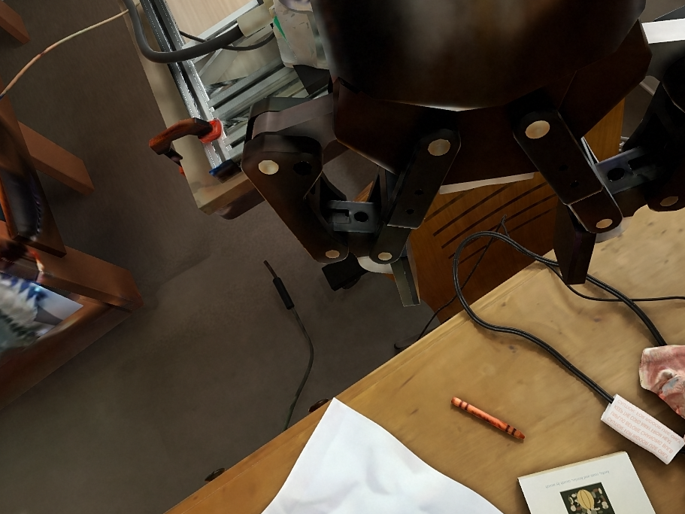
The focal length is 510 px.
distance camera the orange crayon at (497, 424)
about 21.3 in
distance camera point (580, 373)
about 21.1 in
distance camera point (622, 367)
about 20.9 in
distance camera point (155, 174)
about 68.1 in
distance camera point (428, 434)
about 22.2 in
